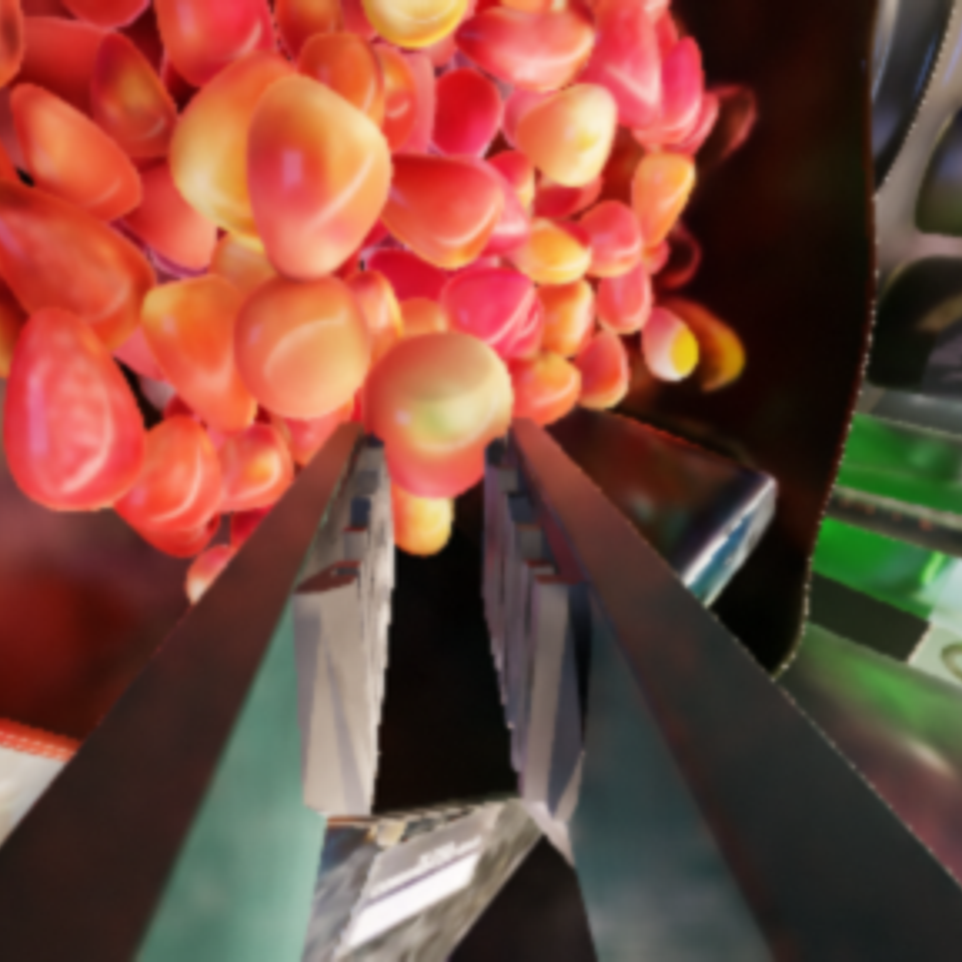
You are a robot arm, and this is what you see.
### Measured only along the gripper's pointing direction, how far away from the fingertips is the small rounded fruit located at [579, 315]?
3.7 inches

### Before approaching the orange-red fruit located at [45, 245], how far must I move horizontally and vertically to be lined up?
2.4 inches left and 1.4 inches up

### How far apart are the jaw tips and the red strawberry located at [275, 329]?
1.5 inches

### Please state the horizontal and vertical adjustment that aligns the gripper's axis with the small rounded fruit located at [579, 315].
1.8 inches right and 0.8 inches up

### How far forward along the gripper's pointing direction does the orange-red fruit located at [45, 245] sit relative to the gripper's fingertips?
0.5 inches

